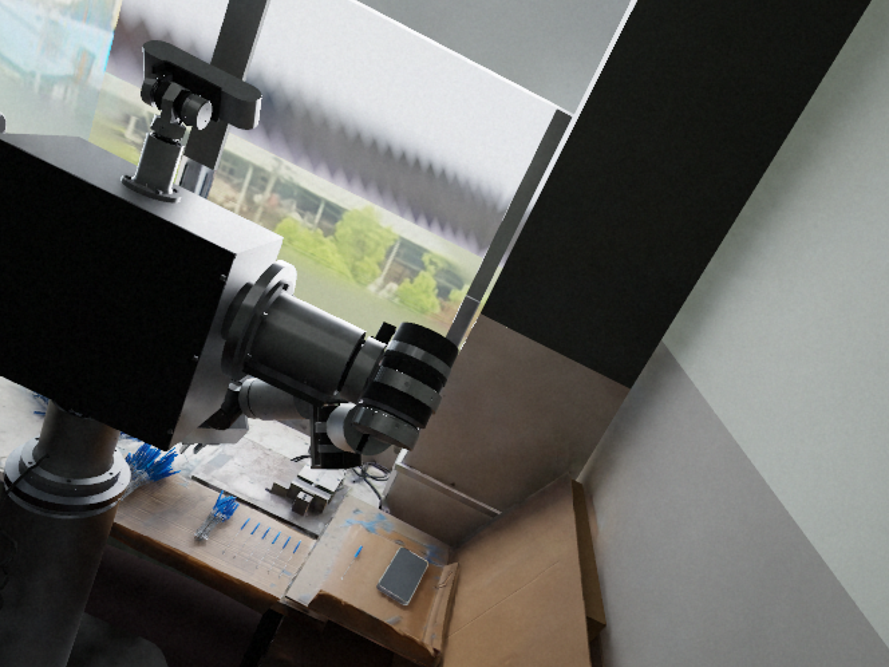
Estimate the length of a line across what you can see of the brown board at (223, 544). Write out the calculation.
Actual size ≈ 37.4 cm
Opposite edges: (126, 495), (293, 579)
Apparent size = √((293 - 126)² + (579 - 495)²) = 187 px
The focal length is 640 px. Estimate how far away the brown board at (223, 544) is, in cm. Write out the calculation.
Distance = focal length × actual size / apparent size = 640 × 37.4 / 187 = 128.0 cm
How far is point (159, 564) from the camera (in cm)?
209.9
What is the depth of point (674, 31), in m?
1.294
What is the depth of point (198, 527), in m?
1.291
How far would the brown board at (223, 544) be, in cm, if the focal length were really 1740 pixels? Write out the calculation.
Distance = focal length × actual size / apparent size = 1740 × 37.4 / 187 = 348.0 cm
